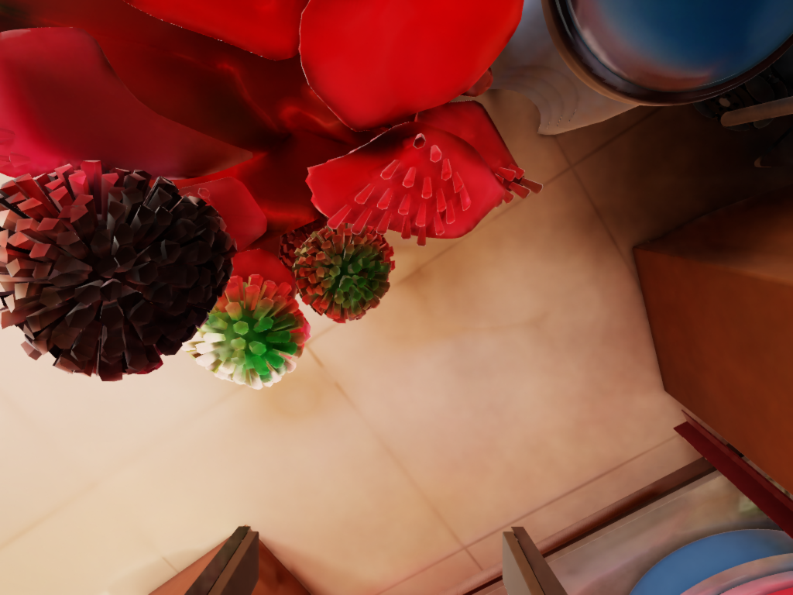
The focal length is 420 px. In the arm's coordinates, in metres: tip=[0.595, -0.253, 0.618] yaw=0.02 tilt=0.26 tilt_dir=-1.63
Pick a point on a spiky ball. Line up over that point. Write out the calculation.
Spiky ball: pixel (328, 258)
Going straight down, the gripper lands at: (402, 248)
Error right in the picture ≈ -0.061 m
Error up in the picture ≈ 0.049 m, ignoring height (the point only appears below the landing spot because of the viewpoint)
Picture right, in the arm's axes = (cos(yaw), sin(yaw)) = (cos(0.02), sin(0.02)) = (1.000, 0.020)
Picture up, in the arm's axes = (-sin(yaw), cos(yaw)) = (-0.020, 1.000)
Move = error right · picture right + error up · picture up = -0.061 · (1.000, 0.020) + 0.049 · (-0.020, 1.000) = (-0.062, 0.048) m
Target = tip + move = (0.595, -0.253) + (-0.062, 0.048) = (0.533, -0.205) m
Length of the move = √((-0.062)² + 0.048²) = 0.078 m
Lined up already (within 0.02 m)? 0.078 ≥ 0.02, so no
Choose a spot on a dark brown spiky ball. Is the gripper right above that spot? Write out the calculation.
Dark brown spiky ball: pixel (108, 258)
Going straight down, the gripper lands at: (402, 248)
Error right in the picture ≈ -0.136 m
Error up in the picture ≈ 0.076 m, ignoring height (the point only appears below the landing spot because of the viewpoint)
Picture right, in the arm's axes = (cos(yaw), sin(yaw)) = (cos(0.02), sin(0.02)) = (1.000, 0.020)
Picture up, in the arm's axes = (-sin(yaw), cos(yaw)) = (-0.020, 1.000)
Move = error right · picture right + error up · picture up = -0.136 · (1.000, 0.020) + 0.076 · (-0.020, 1.000) = (-0.138, 0.073) m
Target = tip + move = (0.595, -0.253) + (-0.138, 0.073) = (0.457, -0.180) m
Length of the move = √((-0.138)² + 0.073²) = 0.156 m
Lined up (within 0.02 m)? 0.156 ≥ 0.02, so no
